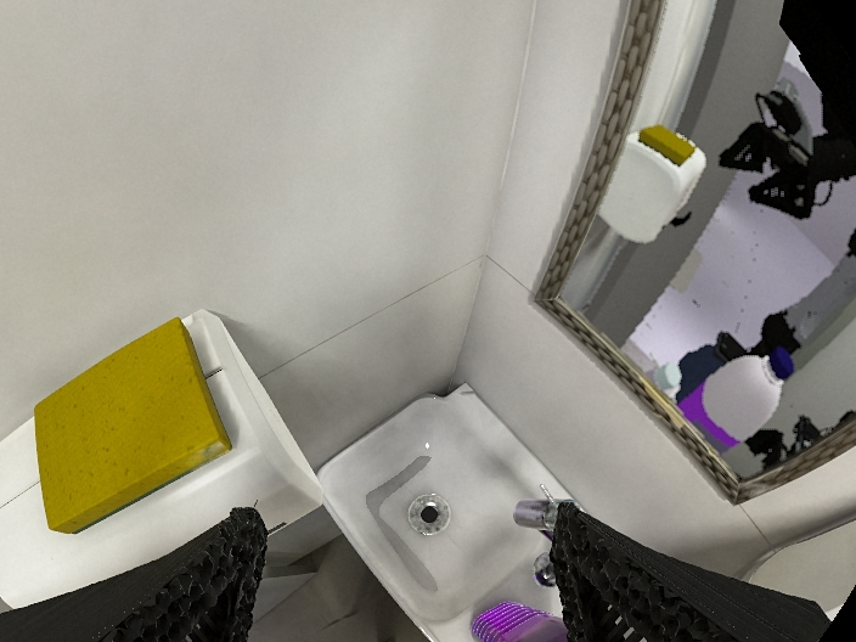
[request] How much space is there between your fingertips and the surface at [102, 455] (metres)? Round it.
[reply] 0.14 m
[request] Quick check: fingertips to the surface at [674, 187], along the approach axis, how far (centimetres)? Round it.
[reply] 13 cm
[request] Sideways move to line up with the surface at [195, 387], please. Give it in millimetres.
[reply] 92 mm to the left
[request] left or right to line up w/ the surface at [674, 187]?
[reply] right
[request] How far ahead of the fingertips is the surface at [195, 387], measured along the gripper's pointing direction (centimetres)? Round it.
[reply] 6 cm
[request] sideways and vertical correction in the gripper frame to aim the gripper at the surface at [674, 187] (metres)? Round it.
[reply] 0.18 m to the right, 0.11 m up
